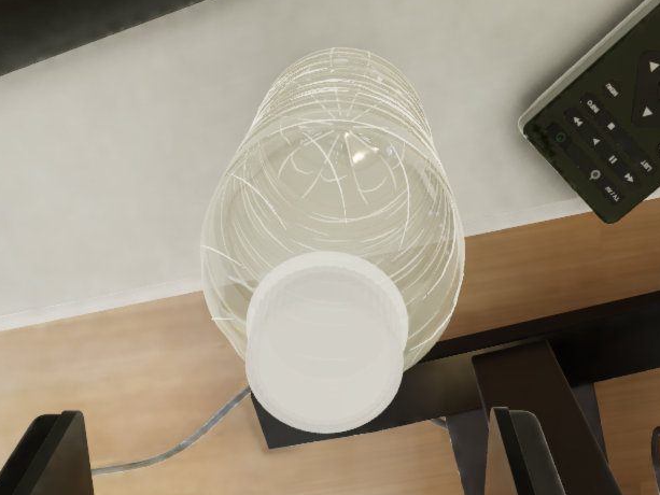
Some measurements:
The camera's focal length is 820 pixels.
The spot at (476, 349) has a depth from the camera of 943 millimeters.
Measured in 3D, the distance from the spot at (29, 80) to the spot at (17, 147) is 29 millimeters.
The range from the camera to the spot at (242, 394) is 1098 millimeters.
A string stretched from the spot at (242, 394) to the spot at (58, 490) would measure 1001 millimeters.
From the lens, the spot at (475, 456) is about 991 millimeters away.
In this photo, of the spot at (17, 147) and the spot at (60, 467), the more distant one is the spot at (17, 147).
